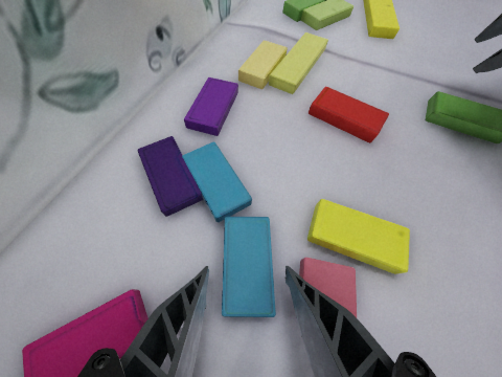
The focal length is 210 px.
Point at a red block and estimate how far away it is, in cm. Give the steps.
Location: (349, 114)
Endpoints: (316, 97), (381, 129)
Size in the image = √((381 − 316)² + (129 − 97)²) = 72 px
Physical size ≈ 6.2 cm
Depth = focal length × physical size ÷ size in the image = 210 × 6.2 ÷ 72 = 18.1 cm
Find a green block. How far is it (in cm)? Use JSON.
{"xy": [488, 127], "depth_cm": 18.2}
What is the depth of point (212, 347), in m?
0.124
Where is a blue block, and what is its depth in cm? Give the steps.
Location: (251, 287)
Endpoints: (248, 217), (248, 317)
Size in the image = 317 − 217 = 100 px
Physical size ≈ 5.9 cm
Depth = focal length × physical size ÷ size in the image = 210 × 5.9 ÷ 100 = 12.4 cm
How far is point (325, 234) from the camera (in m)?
0.140
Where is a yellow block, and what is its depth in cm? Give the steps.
Location: (369, 231)
Endpoints: (354, 258), (369, 214)
Size in the image = √((369 − 354)² + (258 − 214)²) = 46 px
Physical size ≈ 3.1 cm
Depth = focal length × physical size ÷ size in the image = 210 × 3.1 ÷ 46 = 14.2 cm
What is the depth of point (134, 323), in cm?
11.9
